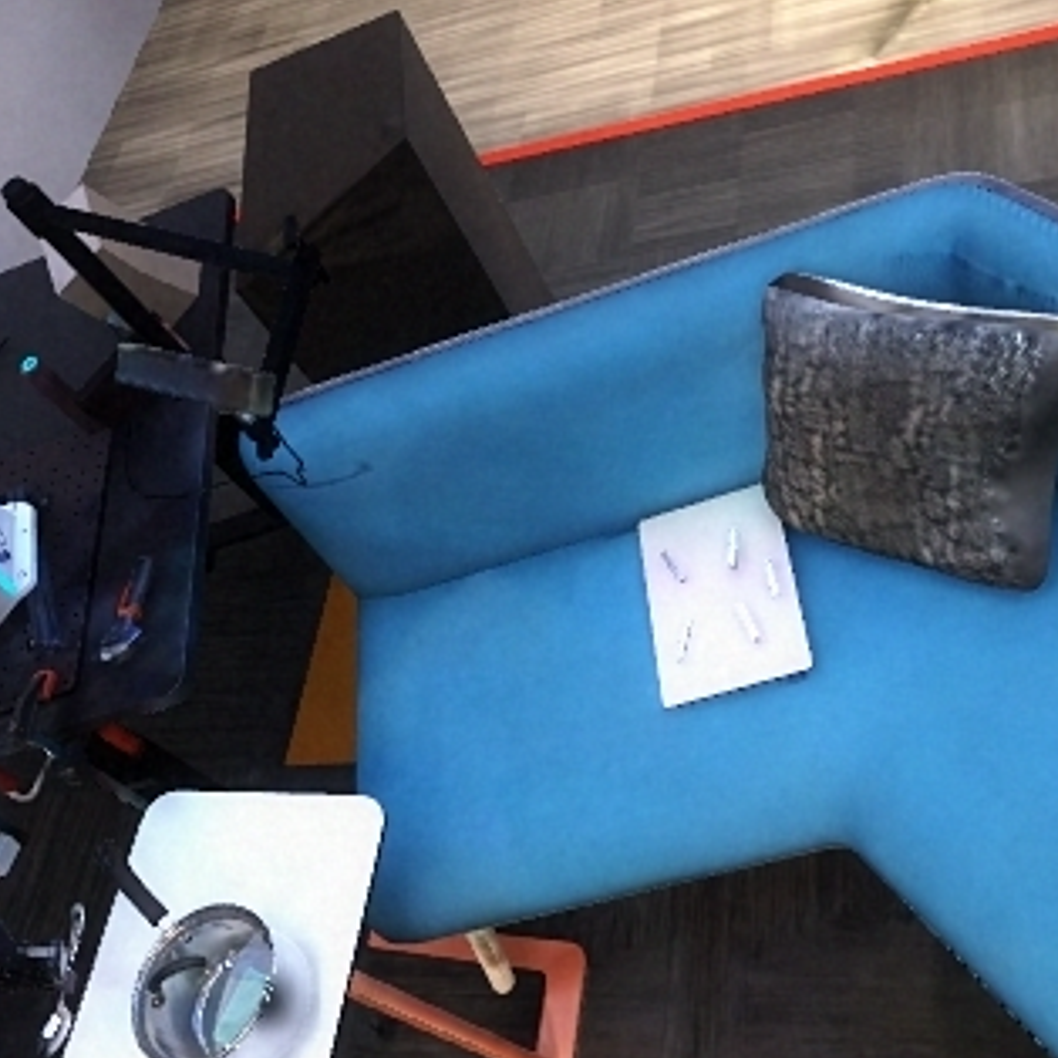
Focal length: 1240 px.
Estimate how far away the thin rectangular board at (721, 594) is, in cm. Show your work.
Actual size ≈ 20.2 cm
Edges: (650, 610), (794, 578)
Apparent size = √((794 - 650)² + (610 - 578)²) = 148 px
Depth = focal length × actual size / apparent size = 1240 × 20.2 / 148 = 169.2 cm
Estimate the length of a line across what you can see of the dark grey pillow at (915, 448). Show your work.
Actual size ≈ 33.3 cm
Edges: (897, 559), (939, 303)
Apparent size = √((939 - 897)² + (559 - 303)²) = 259 px
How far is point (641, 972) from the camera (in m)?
1.93
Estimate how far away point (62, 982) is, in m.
1.35
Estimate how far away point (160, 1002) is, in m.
1.30
